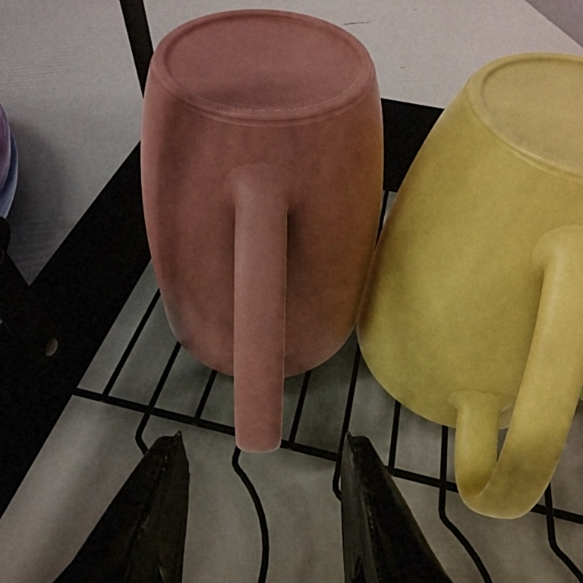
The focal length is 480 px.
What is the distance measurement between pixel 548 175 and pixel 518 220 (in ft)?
0.038

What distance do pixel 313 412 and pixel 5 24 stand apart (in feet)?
1.374

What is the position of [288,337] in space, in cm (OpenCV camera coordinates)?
(-0.1, 1.5, 15.9)

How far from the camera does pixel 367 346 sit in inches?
7.16

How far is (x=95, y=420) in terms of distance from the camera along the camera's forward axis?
197mm

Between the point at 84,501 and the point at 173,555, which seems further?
the point at 84,501

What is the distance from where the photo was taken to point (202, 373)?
0.212 m

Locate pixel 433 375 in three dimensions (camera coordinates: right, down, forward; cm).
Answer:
(4.5, 2.7, 15.4)

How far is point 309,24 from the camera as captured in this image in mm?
140

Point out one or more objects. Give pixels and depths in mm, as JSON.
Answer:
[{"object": "pink mug", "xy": [286, 111], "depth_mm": 110}]

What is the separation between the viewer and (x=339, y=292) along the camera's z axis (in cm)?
15.4

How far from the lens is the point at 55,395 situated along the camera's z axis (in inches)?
6.69

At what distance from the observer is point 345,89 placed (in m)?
0.120

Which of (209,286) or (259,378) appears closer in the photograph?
(259,378)

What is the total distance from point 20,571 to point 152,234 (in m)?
0.124

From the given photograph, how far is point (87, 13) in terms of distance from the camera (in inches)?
16.58

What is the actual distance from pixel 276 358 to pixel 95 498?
109 mm

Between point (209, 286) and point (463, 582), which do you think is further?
point (463, 582)
